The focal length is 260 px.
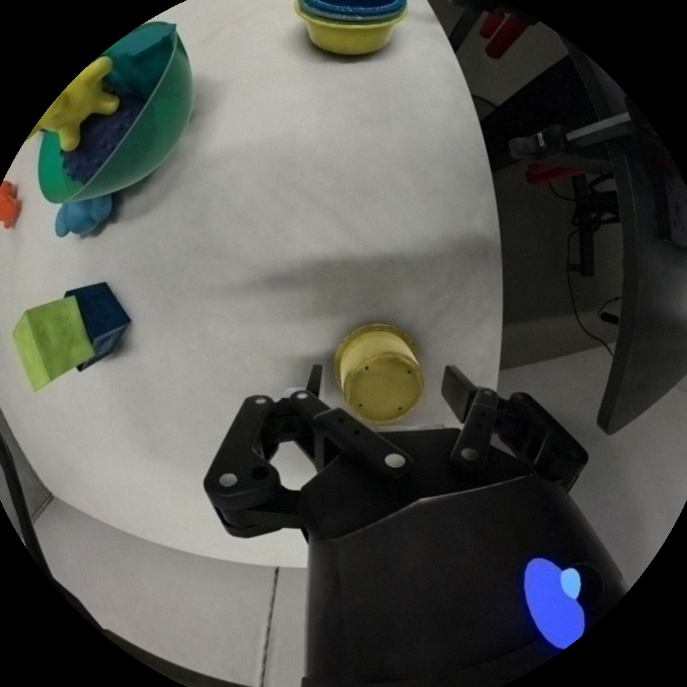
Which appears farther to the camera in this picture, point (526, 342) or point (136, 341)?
point (526, 342)

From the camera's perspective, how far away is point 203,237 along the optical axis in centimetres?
17.2

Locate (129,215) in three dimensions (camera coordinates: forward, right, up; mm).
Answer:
(159, -195, 117)

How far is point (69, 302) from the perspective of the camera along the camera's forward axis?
0.397 ft

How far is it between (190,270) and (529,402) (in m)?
0.247

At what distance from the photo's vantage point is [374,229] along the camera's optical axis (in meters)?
0.174

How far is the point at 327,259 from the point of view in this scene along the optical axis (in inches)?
7.14

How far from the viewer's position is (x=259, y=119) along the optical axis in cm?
14.2

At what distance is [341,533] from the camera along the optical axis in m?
0.052

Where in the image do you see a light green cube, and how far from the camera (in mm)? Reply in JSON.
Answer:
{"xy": [49, 343], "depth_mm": 99}

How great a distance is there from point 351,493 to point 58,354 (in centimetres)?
21.5

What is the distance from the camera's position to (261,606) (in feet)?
0.839

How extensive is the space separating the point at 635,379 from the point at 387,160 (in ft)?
0.815

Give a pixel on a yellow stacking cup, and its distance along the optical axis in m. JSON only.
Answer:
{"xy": [367, 341], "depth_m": 0.167}

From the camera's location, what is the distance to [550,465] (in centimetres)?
6.8

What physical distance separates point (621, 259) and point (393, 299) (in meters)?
1.532

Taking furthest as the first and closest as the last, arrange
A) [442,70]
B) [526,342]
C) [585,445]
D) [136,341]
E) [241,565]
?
[526,342]
[585,445]
[241,565]
[136,341]
[442,70]

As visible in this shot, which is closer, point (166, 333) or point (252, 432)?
point (252, 432)

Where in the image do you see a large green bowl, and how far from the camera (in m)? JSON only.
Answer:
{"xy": [120, 174], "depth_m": 0.097}

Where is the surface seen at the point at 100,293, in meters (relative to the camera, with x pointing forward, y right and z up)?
(0.166, -0.228, 0.047)
